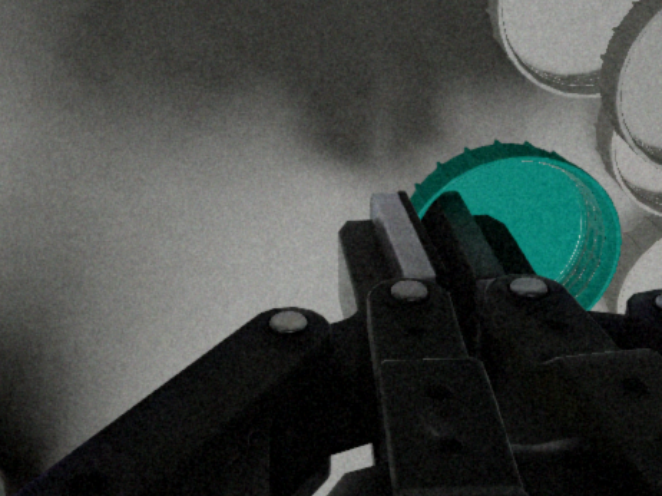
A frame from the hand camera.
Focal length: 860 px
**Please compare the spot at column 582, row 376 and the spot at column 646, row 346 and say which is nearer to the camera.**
the spot at column 582, row 376

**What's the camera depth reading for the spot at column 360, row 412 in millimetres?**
124 millimeters

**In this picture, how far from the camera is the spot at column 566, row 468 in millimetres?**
97 millimeters

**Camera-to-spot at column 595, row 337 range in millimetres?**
116 millimeters

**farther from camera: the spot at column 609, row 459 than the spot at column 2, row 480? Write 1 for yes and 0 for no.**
0

